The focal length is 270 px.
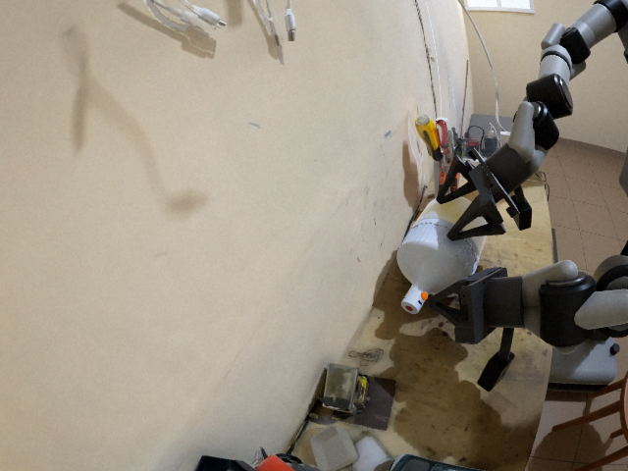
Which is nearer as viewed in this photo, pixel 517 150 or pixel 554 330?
pixel 554 330

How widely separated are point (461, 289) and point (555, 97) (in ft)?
0.961

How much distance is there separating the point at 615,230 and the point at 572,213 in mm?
369

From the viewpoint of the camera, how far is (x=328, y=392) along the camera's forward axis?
306 millimetres

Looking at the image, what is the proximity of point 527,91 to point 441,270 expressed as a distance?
29.5 cm

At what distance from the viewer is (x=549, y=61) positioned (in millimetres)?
261

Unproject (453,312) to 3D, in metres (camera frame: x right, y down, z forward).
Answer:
(0.180, 0.099, 0.308)

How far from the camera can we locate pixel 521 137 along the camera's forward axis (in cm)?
25.2

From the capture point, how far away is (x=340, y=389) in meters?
0.305

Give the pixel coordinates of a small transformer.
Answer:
[347,380]

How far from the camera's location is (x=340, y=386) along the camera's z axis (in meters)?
0.308

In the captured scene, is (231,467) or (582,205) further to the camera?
(582,205)

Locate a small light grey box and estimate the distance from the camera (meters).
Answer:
[325, 447], 0.288 meters

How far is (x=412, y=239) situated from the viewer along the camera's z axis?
1.236 ft

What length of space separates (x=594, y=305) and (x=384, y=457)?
0.969 feet

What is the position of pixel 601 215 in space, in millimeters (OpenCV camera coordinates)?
(1959, -137, 1096)

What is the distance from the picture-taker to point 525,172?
10.28 inches

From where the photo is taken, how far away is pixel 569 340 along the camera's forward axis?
136 millimetres

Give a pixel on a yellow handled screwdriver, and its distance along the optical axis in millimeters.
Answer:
(432, 138), 428 millimeters

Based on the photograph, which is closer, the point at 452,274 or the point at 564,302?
the point at 564,302
